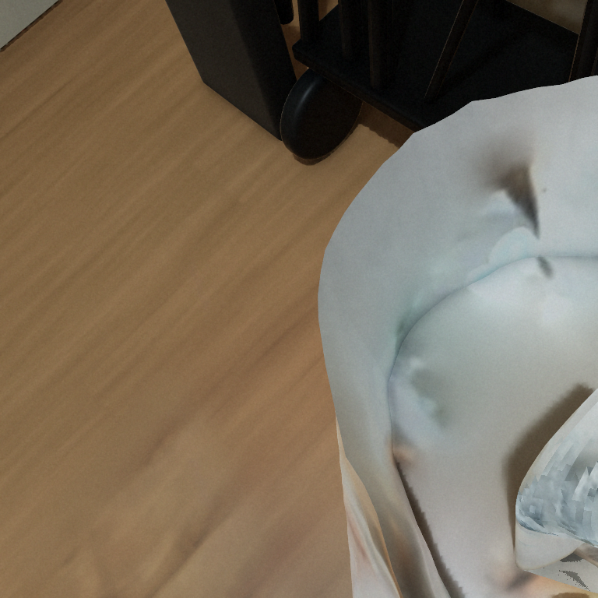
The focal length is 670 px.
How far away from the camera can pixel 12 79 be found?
1.239m

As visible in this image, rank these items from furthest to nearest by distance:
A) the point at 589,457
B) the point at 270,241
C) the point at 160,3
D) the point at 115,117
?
the point at 160,3 > the point at 115,117 > the point at 270,241 > the point at 589,457

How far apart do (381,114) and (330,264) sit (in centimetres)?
66.9

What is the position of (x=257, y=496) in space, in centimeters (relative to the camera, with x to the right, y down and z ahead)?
(-5.1, 24.3, 83.0)

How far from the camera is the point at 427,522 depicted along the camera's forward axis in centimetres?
50.2

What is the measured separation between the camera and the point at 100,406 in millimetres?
925

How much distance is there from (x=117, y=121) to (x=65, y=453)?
1.835 ft

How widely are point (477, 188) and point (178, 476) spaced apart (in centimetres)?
55.5

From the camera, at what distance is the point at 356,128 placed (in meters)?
1.034

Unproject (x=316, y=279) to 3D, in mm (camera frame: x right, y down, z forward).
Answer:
(24, -27, 939)

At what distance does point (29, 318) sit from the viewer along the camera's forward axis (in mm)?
1010

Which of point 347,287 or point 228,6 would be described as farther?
point 228,6

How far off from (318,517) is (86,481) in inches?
12.26

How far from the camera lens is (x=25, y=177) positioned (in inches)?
44.55

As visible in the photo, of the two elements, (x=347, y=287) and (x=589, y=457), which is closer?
(x=589, y=457)

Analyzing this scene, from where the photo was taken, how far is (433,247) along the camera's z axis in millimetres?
527

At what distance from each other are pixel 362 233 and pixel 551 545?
22.4 centimetres

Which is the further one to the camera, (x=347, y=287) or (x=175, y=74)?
(x=175, y=74)

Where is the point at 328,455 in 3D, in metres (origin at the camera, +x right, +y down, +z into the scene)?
(0.036, 0.193, 0.834)

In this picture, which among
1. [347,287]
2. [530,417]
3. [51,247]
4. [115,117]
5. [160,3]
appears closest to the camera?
[347,287]

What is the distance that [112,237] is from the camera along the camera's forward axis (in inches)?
41.02

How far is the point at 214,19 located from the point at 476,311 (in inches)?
22.25

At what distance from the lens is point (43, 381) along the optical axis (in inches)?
37.80
